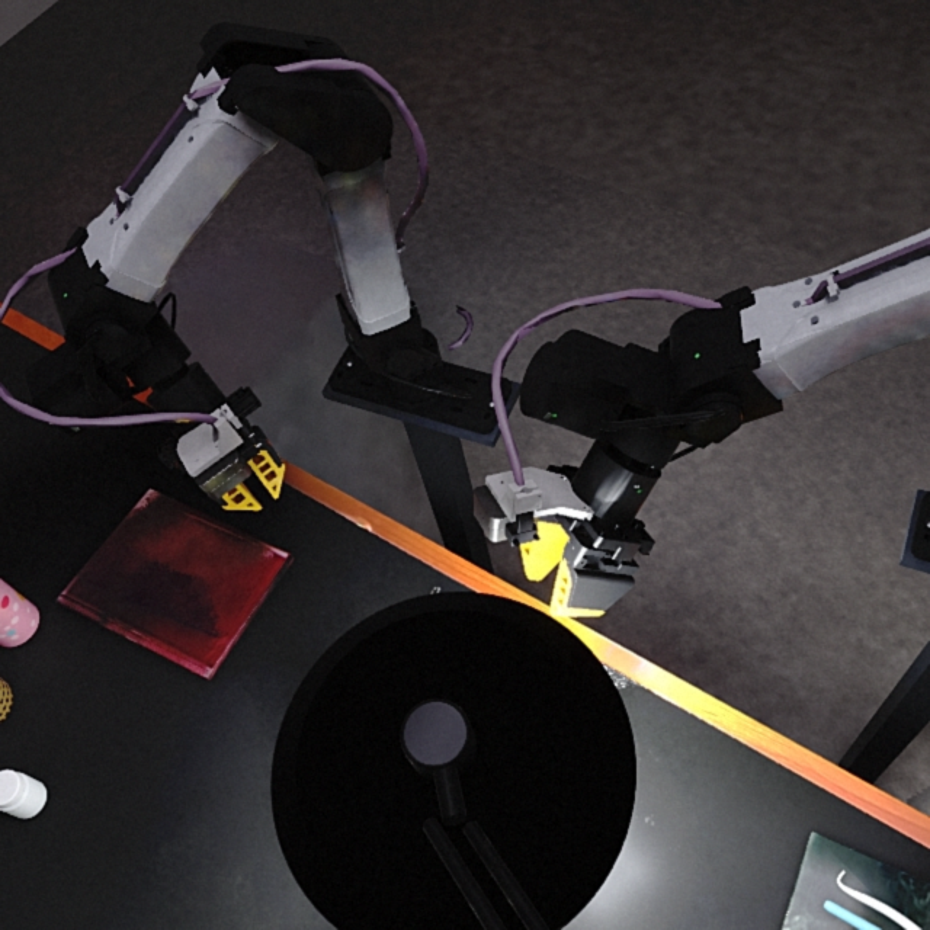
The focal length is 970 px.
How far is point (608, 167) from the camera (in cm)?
236.6
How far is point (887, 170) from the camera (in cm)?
223.9
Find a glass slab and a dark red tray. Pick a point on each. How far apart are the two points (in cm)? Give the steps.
Glass slab: at (820, 887), depth ≈ 75.9 cm
Dark red tray: at (153, 583), depth ≈ 98.0 cm
Difference across the image ≈ 63.2 cm
Depth difference = 98.0 - 75.9 = 22.1 cm
Straight-line distance = sqrt(difference across the image^2 + depth difference^2) = sqrt(63.2^2 + 22.1^2) = 67.0 cm
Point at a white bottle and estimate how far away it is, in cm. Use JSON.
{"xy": [25, 810], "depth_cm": 86.3}
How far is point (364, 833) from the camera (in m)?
0.58
